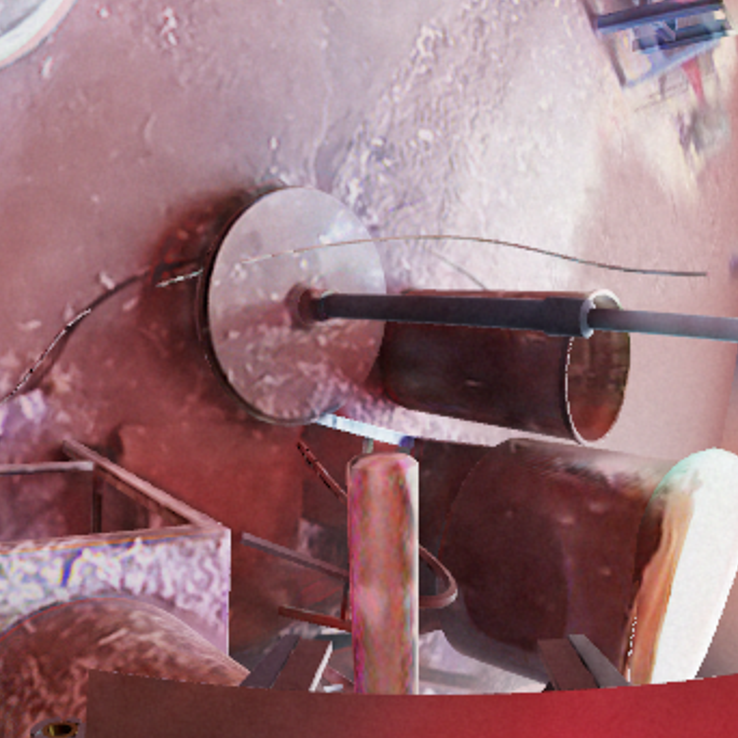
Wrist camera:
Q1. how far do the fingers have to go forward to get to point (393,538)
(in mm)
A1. 19 millimeters ahead.

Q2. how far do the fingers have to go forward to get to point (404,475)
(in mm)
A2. 19 millimeters ahead.

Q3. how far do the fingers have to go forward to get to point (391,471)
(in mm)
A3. 17 millimeters ahead.

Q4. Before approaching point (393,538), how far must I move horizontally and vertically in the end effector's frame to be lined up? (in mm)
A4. Move the gripper 11 millimeters to the left and 31 millimeters up.

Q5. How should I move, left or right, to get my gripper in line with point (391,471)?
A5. Left, that's it.

